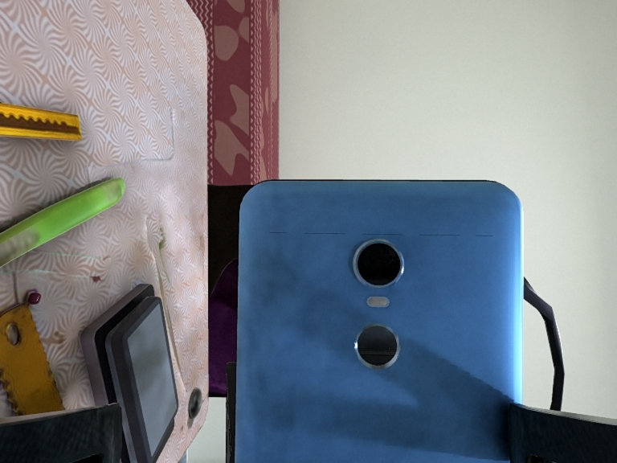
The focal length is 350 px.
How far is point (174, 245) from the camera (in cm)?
33.2
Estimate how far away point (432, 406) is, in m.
0.09
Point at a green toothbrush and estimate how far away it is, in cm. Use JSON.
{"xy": [18, 239], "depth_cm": 15.6}
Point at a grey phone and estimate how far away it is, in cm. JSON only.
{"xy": [152, 364], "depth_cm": 24.4}
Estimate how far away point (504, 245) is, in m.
0.09
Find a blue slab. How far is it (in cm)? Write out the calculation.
Pixel: (314, 233)
Opposite edges: (236, 320), (522, 322)
Apparent span = √((522 - 236)² + (322 - 320)²) = 286 px
Actual span ≈ 7.2 cm
Distance = focal length · actual span / apparent span = 350 · 7.2 / 286 = 8.8 cm
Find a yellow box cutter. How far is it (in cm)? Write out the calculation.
Pixel: (42, 121)
Opposite edges: (39, 138), (41, 109)
Apparent span = √((41 - 39)² + (138 - 109)²) = 29 px
Actual span ≈ 1.4 cm
Distance = focal length · actual span / apparent span = 350 · 1.4 / 29 = 16.9 cm
